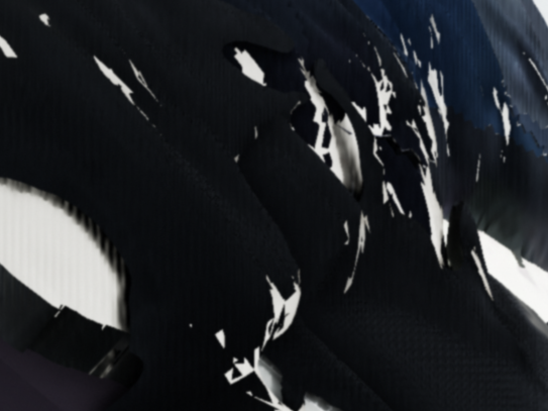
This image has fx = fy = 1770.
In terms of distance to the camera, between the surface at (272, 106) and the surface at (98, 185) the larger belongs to the surface at (272, 106).
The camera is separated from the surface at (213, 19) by 707 millimeters.
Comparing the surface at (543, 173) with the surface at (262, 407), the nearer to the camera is the surface at (262, 407).
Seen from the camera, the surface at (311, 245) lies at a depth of 674 millimeters.
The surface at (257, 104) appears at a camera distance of 699 millimeters.
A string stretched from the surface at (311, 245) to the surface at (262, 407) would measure 112 millimeters.
